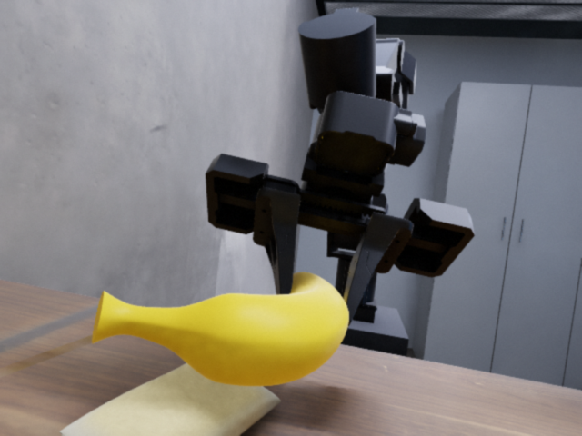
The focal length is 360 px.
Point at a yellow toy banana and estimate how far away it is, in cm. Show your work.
Location: (267, 329)
Endpoints: (217, 296), (225, 384)
Apparent size = √((225 − 217)² + (384 − 296)²) = 88 px
True size ≈ 3.3 cm
Depth = focal length × true size ÷ apparent size = 360 × 3.3 ÷ 88 = 13.5 cm
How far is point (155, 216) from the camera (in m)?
0.892
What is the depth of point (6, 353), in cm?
28.8
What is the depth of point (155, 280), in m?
0.921
